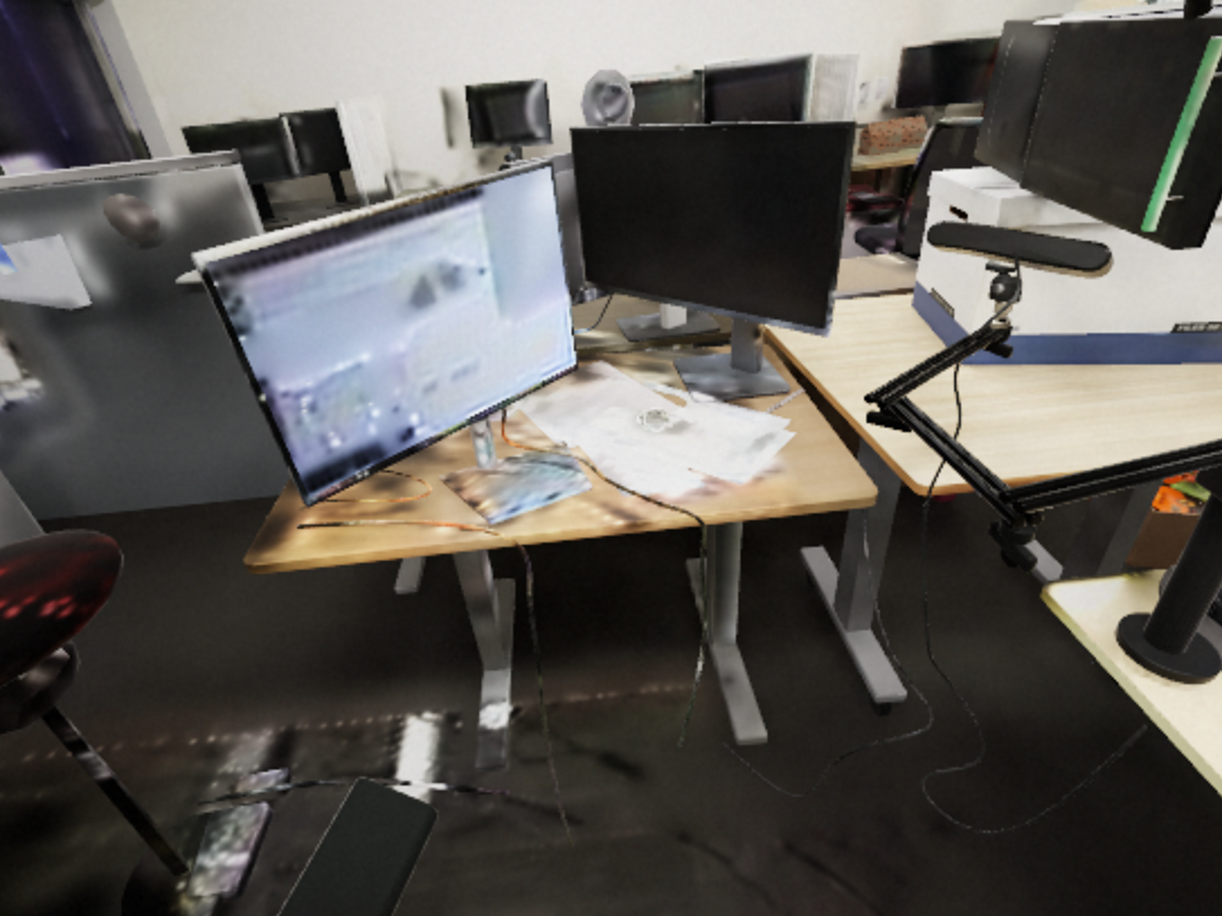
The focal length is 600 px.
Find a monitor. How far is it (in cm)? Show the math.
Pixel: (739, 219)
Edges: (713, 124), (719, 400)
Apparent size = sqrt((719 - 713)**2 + (400 - 124)**2) = 276 px
Actual size ~ 52.0 cm
Depth = focal length * actual size / apparent size = 600 * 52.0 / 276 = 113.0 cm
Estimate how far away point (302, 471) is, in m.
0.822
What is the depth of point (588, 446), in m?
1.127
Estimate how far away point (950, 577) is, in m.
1.717
